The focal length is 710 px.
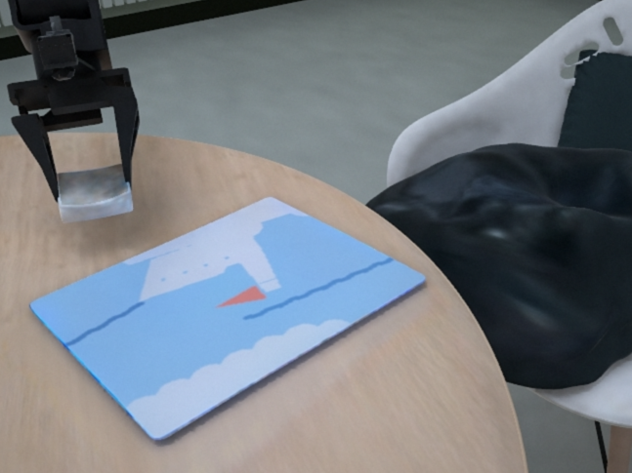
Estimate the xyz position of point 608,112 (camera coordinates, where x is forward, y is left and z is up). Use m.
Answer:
(1.176, -0.480, 0.203)

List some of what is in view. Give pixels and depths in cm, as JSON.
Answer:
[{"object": "white chair", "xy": [472, 118], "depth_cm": 120.5}]

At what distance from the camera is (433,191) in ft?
3.329

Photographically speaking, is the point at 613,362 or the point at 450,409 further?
the point at 613,362

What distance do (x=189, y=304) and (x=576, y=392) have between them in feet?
1.878

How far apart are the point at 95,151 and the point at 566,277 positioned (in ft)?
1.940

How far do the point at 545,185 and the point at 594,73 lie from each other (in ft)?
1.007

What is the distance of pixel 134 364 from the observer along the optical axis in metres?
0.507

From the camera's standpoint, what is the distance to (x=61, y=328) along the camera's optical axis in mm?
544

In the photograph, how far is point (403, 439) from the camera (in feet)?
1.477

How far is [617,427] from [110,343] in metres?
0.772

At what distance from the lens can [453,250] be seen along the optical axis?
34.22 inches

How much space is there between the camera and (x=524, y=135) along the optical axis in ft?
4.121

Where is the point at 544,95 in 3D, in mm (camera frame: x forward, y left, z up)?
(1232, -393, 244)

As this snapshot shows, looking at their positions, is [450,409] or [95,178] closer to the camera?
[450,409]

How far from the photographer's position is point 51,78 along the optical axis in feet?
1.974

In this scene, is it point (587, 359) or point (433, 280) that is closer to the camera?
point (433, 280)

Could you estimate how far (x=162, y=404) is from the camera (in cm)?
47.2
